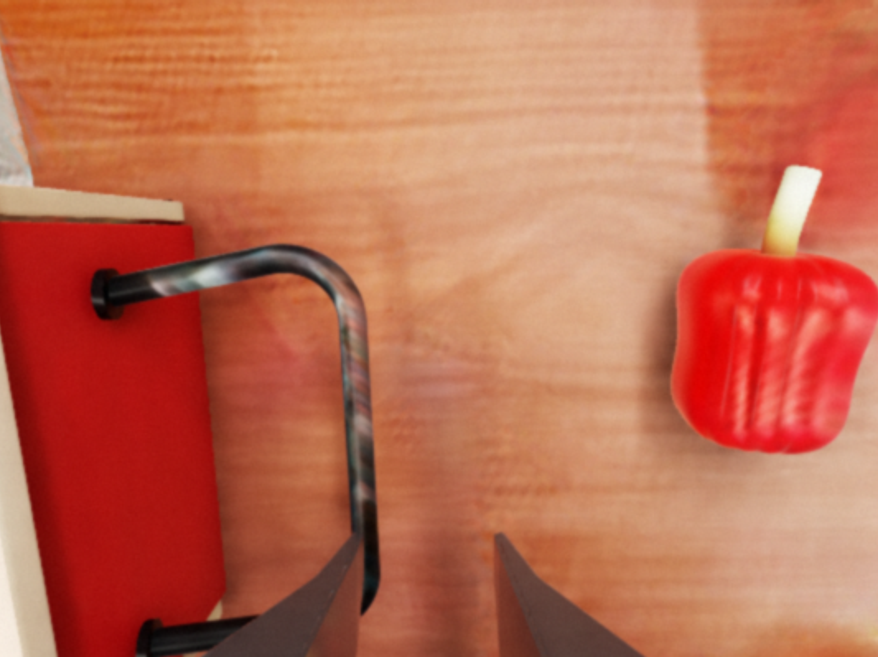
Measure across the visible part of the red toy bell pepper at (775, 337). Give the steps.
True size: about 7.6 cm
Edges: (767, 454), (788, 166)
Size in pixels = sqrt((788 - 767)^2 + (454 - 166)^2) = 289 px
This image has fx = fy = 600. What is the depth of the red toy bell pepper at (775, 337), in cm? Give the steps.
Depth = focal length * true size / size in pixels = 600 * 7.6 / 289 = 15.8 cm
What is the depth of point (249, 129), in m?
0.187
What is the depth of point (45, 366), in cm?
12.4
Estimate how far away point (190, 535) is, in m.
0.185
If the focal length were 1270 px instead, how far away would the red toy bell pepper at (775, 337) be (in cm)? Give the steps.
Depth = focal length * true size / size in pixels = 1270 * 7.6 / 289 = 33.4 cm
